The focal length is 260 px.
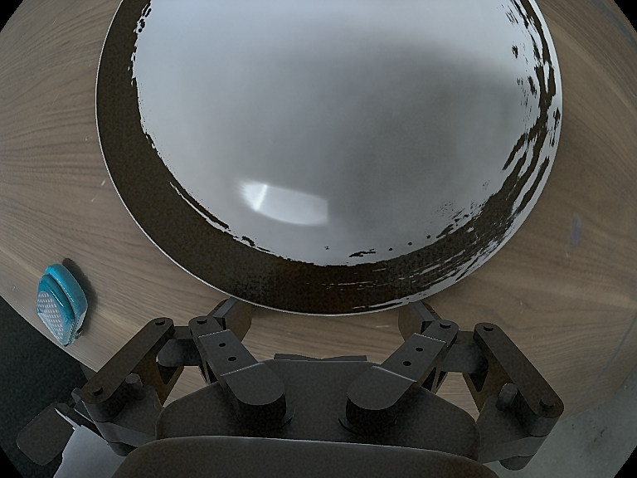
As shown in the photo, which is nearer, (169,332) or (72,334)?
(169,332)

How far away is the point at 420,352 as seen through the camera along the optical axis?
0.070 meters

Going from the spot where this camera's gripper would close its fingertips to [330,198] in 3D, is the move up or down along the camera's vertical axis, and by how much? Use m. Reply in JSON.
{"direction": "up", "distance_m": 0.058}

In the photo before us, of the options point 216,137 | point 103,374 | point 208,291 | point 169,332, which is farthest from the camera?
point 208,291

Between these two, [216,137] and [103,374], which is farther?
[216,137]

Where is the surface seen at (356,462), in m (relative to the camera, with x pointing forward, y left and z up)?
(0.019, -0.004, -0.022)

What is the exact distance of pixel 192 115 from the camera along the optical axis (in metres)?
0.112

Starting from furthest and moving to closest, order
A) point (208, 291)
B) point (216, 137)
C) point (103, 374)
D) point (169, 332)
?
point (208, 291) → point (216, 137) → point (169, 332) → point (103, 374)

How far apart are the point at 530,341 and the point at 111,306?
13.49 inches

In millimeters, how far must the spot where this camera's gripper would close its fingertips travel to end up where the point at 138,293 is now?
131

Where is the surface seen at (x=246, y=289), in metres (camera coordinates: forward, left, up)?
(0.129, 0.037, -0.026)

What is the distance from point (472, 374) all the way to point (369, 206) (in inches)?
3.57

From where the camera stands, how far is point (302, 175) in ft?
0.396

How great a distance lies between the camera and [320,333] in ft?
0.502

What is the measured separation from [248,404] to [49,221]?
9.49 inches

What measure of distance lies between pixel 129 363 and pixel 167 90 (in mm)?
128

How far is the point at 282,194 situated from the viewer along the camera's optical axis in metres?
0.124

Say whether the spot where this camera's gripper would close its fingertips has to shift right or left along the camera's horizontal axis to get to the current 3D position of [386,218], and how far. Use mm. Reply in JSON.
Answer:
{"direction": "right", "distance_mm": 30}

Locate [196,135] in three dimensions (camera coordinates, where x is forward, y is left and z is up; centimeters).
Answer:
(11.6, 6.2, 5.2)

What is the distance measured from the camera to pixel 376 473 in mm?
18

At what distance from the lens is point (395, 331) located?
0.151 meters

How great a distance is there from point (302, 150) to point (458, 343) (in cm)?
10.8

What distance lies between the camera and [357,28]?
9.5 centimetres

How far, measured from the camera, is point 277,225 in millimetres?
128

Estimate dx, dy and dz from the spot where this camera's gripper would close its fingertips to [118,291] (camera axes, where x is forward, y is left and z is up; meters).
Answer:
(0.006, 0.155, -0.001)

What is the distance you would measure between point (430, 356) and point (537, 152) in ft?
0.394

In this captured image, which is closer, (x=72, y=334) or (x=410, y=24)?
(x=410, y=24)
